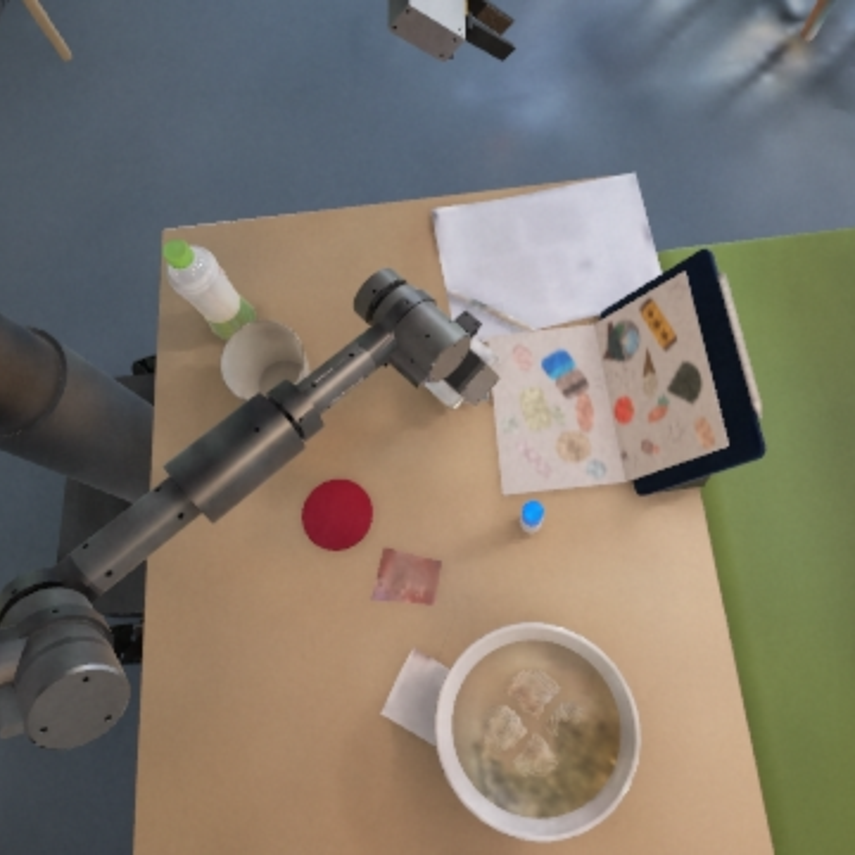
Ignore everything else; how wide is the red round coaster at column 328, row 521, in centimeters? Around 9.2 centimetres
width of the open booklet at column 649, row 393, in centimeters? Around 27.2 centimetres
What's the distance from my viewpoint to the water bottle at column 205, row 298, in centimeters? Around 88.8 centimetres
